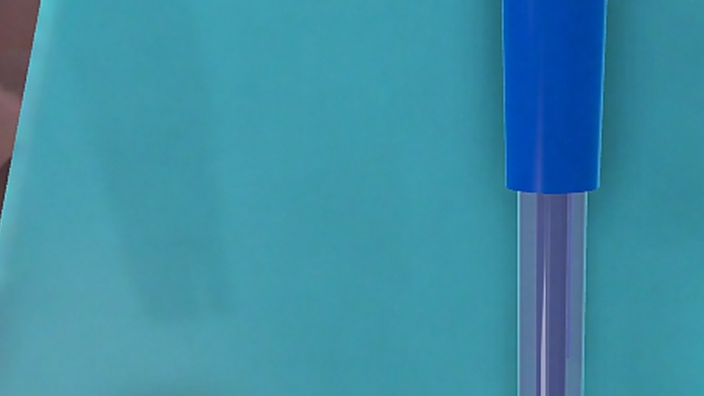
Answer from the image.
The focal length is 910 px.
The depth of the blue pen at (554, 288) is 8.0cm.
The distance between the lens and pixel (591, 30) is 7.6cm.
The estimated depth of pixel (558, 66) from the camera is 7.6cm.
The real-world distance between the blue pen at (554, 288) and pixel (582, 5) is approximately 2.5cm.
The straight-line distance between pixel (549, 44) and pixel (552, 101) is 0.5cm.
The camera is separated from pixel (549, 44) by 7.6cm.
